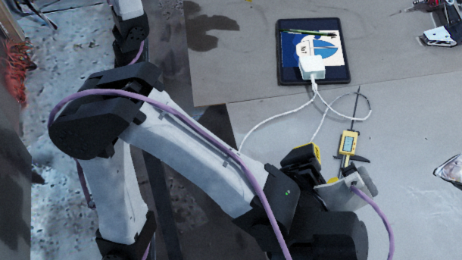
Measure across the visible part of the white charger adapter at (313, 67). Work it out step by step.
True size ≈ 5.9 cm
Edge pixels: (299, 67), (324, 67)
Apparent size = 324 − 299 = 25 px
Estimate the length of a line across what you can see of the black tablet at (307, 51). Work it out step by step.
True size ≈ 16.3 cm
Edge pixels: (277, 52), (346, 50)
Apparent size = √((346 − 277)² + (52 − 50)²) = 69 px
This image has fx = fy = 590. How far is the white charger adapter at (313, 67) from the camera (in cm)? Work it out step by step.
Distance = focal length × true size / apparent size = 590 × 5.9 / 25 = 139.2 cm
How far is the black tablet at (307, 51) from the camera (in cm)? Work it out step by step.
Distance = focal length × true size / apparent size = 590 × 16.3 / 69 = 139.4 cm
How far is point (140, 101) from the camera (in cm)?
66.6
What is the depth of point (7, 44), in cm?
260.1
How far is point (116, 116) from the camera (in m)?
0.63
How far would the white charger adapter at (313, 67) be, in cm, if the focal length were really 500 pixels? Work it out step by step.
Distance = focal length × true size / apparent size = 500 × 5.9 / 25 = 118.0 cm
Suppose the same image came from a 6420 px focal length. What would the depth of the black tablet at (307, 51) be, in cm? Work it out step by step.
Distance = focal length × true size / apparent size = 6420 × 16.3 / 69 = 1516.6 cm
